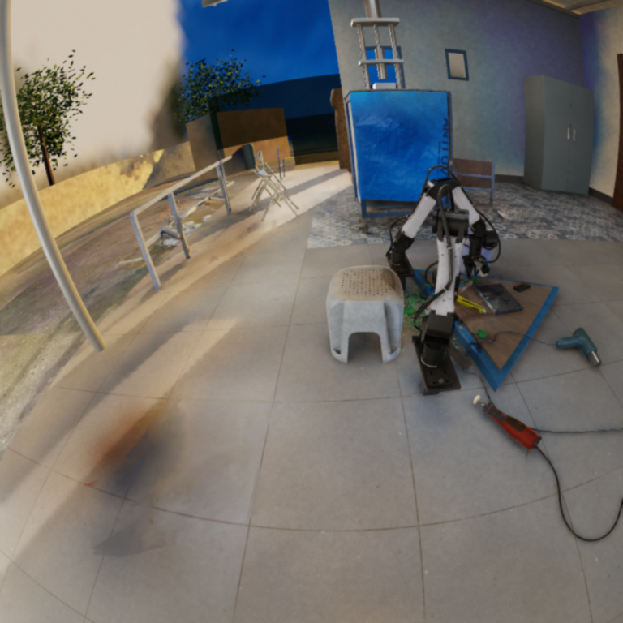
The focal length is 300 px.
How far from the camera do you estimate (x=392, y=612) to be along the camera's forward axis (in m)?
0.39

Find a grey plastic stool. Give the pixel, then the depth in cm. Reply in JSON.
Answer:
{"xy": [350, 288], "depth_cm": 102.9}

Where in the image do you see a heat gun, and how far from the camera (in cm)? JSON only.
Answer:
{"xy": [577, 338], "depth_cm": 84.8}

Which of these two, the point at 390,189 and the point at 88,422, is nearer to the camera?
the point at 88,422

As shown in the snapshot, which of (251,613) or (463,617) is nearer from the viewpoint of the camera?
(463,617)

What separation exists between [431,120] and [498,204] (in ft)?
4.61

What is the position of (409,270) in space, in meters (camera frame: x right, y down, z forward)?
(0.412, -0.172, 1.229)

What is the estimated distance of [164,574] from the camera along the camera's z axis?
476mm

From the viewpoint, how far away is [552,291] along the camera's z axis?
1122mm

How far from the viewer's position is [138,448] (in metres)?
0.81

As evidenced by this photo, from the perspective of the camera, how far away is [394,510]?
23.27 inches

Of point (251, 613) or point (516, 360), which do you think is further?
point (516, 360)

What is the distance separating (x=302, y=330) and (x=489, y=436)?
79.3 cm

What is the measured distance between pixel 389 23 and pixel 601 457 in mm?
2509

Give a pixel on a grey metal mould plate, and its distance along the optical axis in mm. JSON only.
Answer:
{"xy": [498, 299], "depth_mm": 1096}

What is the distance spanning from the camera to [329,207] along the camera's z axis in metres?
2.71

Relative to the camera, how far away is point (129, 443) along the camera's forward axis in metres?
0.82

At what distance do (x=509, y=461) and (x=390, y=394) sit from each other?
1.368 feet

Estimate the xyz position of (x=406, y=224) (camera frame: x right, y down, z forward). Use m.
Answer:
(0.397, -0.363, 1.191)

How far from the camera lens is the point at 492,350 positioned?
90.2 centimetres
